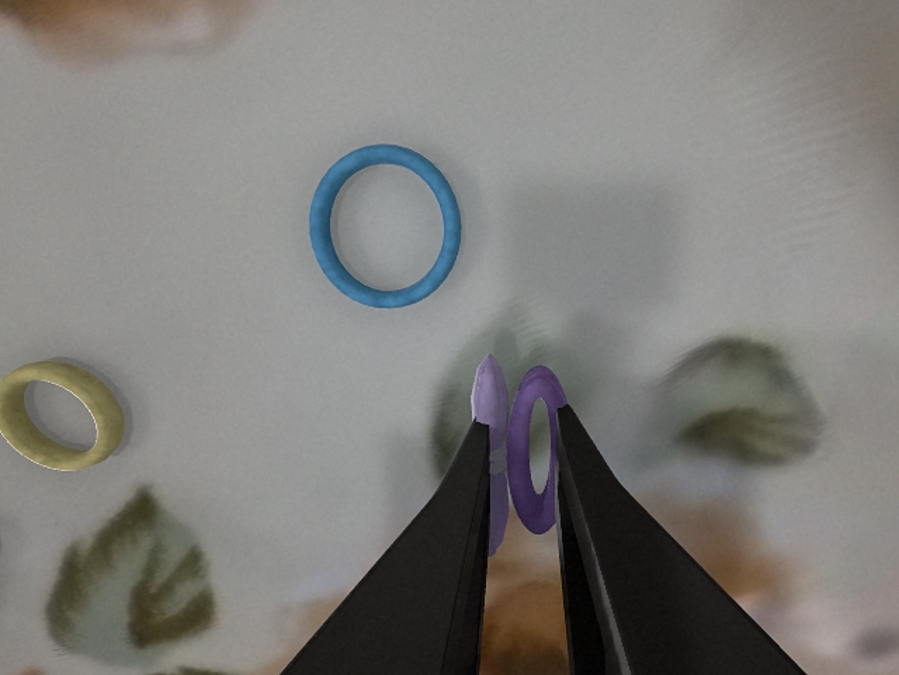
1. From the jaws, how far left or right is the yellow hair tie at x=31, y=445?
5.4 inches left
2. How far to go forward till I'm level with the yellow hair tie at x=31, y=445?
0.5 inches
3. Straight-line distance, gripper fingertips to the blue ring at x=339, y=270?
2.4 inches
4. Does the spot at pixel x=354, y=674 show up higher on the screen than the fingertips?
no
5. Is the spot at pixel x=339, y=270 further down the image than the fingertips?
no
